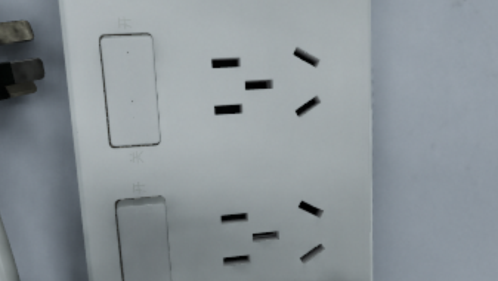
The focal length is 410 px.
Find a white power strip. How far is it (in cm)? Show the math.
Location: (234, 263)
Edge pixels: (80, 197), (372, 194)
Apparent span = sqrt((372 - 80)**2 + (197 - 194)**2) = 292 px
Real span ~ 8.6 cm
Depth = focal length * real span / apparent span = 410 * 8.6 / 292 = 12.1 cm
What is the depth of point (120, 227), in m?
0.11
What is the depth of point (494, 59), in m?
0.15
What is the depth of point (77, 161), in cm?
11.3
